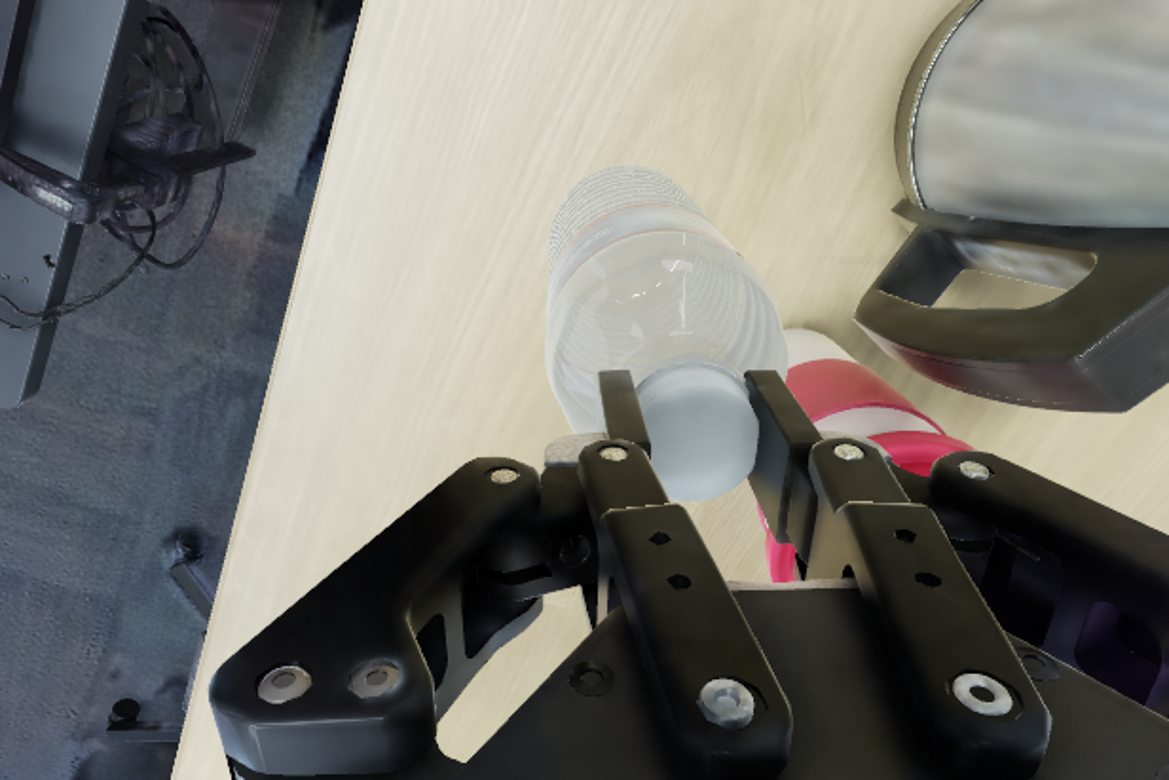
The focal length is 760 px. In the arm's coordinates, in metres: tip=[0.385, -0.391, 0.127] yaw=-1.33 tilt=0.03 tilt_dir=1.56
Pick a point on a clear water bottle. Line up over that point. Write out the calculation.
Clear water bottle: pixel (659, 276)
Spot straight below the gripper: (633, 238)
Error right in the image ≈ -0.004 m
Error up in the image ≈ 0.025 m, after correcting for the viewing angle (in raw pixels, the point is below the landing spot)
Image right, in the arm's axes = (cos(yaw), sin(yaw)) = (cos(-1.33), sin(-1.33)) = (0.238, -0.971)
Image up, in the arm's axes = (-sin(yaw), cos(yaw)) = (0.971, 0.238)
Move = error right × image right + error up × image up = -0.004 × (0.238, -0.971) + 0.025 × (0.971, 0.238) = (0.023, 0.010) m
New position = tip + move = (0.385, -0.391) + (0.023, 0.010) = (0.408, -0.381) m
Length of the move = √(0.023² + 0.010²) = 0.025 m
Lined up before the move (within 0.02 m)? 0.025 ≥ 0.02, so no
